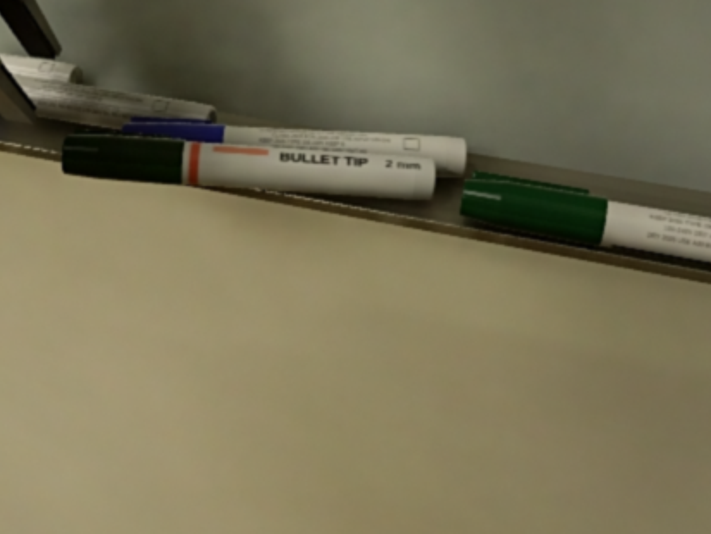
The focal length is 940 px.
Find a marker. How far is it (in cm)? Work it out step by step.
Pixel: (401, 183)
Endpoints: (182, 162), (435, 179)
Span in the image = √((435 − 182)² + (179 − 162)²) = 254 px
Real span ≈ 9.5 cm
Depth = focal length × real span / span in the image = 940 × 9.5 / 254 = 35.2 cm
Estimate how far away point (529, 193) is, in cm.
33.7
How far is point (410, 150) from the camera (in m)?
0.366
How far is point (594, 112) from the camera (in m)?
0.365
